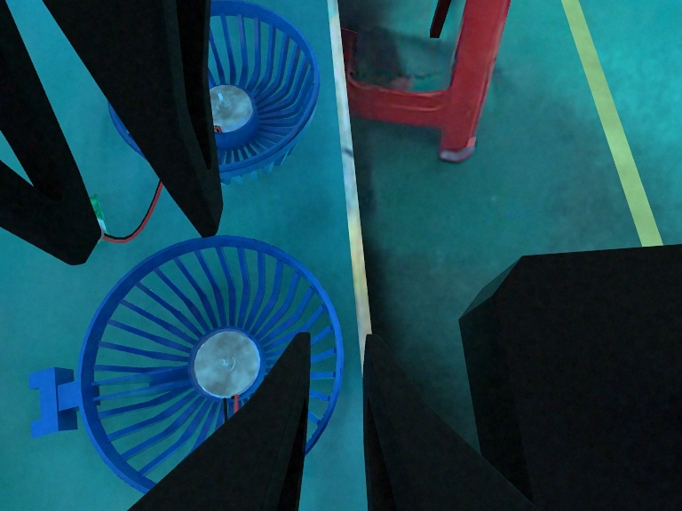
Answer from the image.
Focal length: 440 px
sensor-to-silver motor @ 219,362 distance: 15.3 cm
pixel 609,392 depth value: 65.4 cm
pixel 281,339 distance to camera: 17.7 cm
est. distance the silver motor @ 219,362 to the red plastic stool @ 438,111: 89.9 cm
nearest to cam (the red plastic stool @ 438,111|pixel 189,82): pixel 189,82
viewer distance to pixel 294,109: 21.0 cm
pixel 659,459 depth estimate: 62.6 cm
